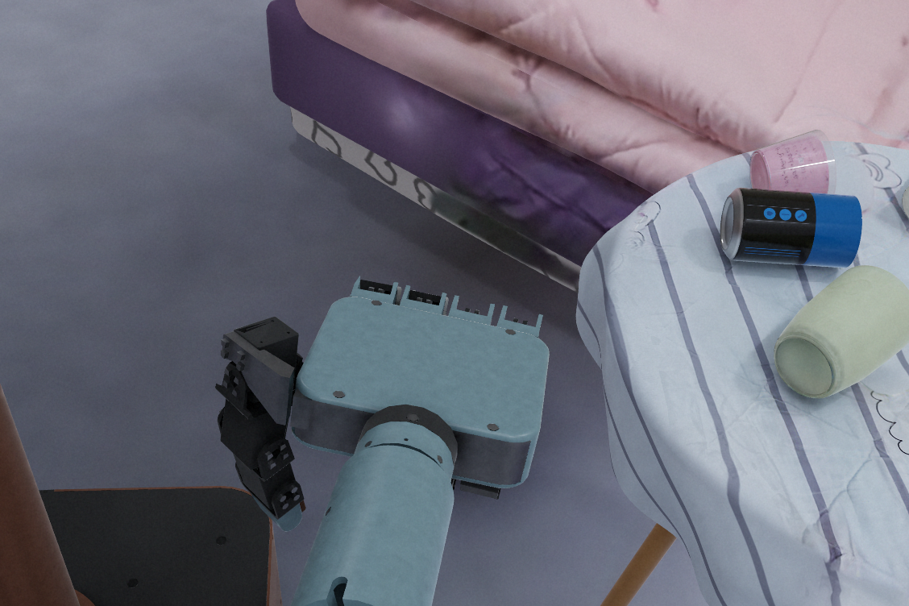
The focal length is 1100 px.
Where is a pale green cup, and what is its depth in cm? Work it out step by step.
Position in the image: (857, 346)
Edges: (784, 381), (904, 285)
Span in the image = √((904 − 784)² + (381 − 285)²) = 154 px
Actual span ≈ 12.6 cm
Depth = focal length × actual span / span in the image = 1100 × 12.6 / 154 = 90.0 cm
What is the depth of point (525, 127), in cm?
186.4
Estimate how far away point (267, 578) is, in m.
1.276
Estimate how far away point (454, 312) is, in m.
0.549
